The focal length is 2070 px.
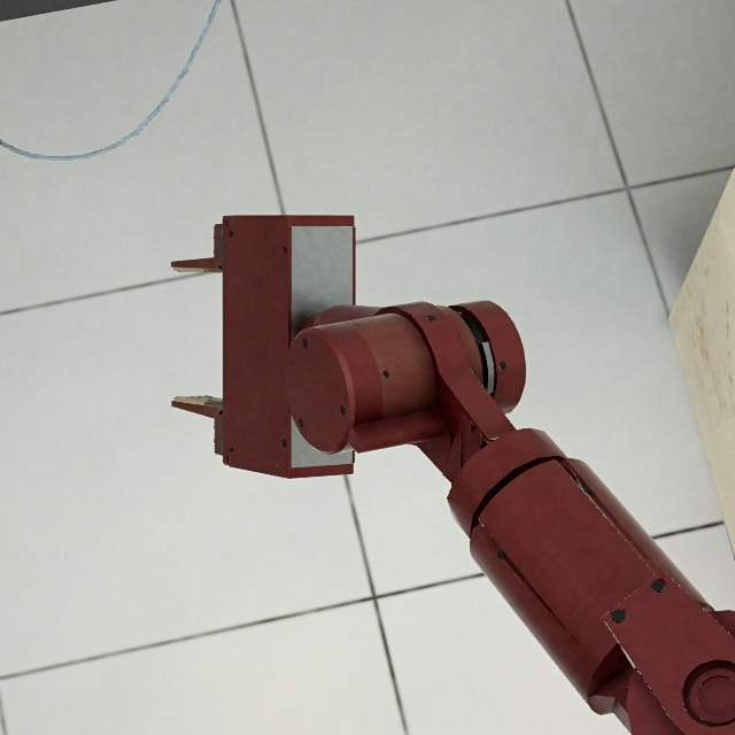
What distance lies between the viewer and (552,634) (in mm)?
865

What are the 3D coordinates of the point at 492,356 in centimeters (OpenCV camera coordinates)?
(5.9, -0.5, 97.4)

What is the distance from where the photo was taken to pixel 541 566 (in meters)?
0.871

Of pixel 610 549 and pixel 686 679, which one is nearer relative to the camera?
pixel 686 679

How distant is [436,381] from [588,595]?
14.4 centimetres

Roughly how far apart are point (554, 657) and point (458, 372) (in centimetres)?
14.9

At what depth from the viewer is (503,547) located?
887 millimetres

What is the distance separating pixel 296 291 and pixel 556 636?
0.312m

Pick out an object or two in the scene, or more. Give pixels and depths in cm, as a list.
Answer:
- light blue cord (209, 23): 178.7 cm

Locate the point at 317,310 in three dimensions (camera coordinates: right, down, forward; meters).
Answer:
(-0.027, -0.031, 1.117)

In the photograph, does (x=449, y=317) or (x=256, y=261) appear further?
(x=256, y=261)

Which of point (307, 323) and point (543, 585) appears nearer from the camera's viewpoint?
point (543, 585)

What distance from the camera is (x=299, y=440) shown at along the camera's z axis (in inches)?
43.90

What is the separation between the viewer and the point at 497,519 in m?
0.891

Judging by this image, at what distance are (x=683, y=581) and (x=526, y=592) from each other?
6.6 cm

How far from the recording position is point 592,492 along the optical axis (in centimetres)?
89.1

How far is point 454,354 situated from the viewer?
37.62 inches

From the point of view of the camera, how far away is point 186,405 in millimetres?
1228
